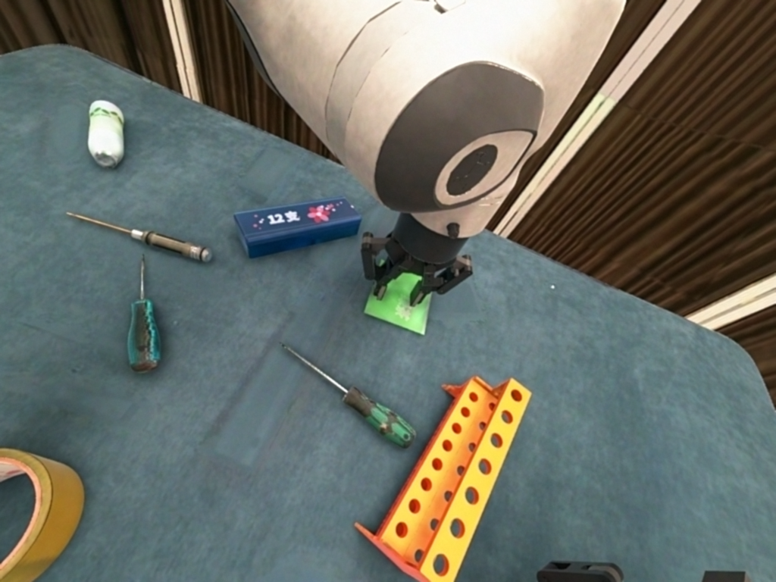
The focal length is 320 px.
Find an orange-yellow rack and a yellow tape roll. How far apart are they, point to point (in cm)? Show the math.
Orange-yellow rack: at (464, 419), depth ≈ 32.4 cm
Yellow tape roll: at (61, 484), depth ≈ 24.1 cm
Offset across the image ≈ 32.4 cm
Depth offset = 32.4 − 24.1 = 8.3 cm
Total distance = √(offset across the image² + depth offset²) = √(32.4² + 8.3²) = 33.4 cm
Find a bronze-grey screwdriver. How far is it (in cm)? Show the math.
Position in the image: (196, 254)
Opposite edges: (66, 213), (212, 256)
Size in pixels = √((212 − 66)² + (256 − 213)²) = 152 px
Actual size ≈ 17.7 cm
Distance = focal length × actual size ÷ size in pixels = 320 × 17.7 ÷ 152 = 37.3 cm
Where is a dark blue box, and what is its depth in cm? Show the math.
Position in the image: (334, 217)
Opposite edges: (239, 229), (356, 210)
Size in pixels = √((356 − 239)² + (229 − 210)²) = 119 px
Actual size ≈ 16.1 cm
Distance = focal length × actual size ÷ size in pixels = 320 × 16.1 ÷ 119 = 43.3 cm
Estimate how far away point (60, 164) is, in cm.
43.4
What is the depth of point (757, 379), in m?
0.55
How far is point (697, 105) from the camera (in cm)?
61.4
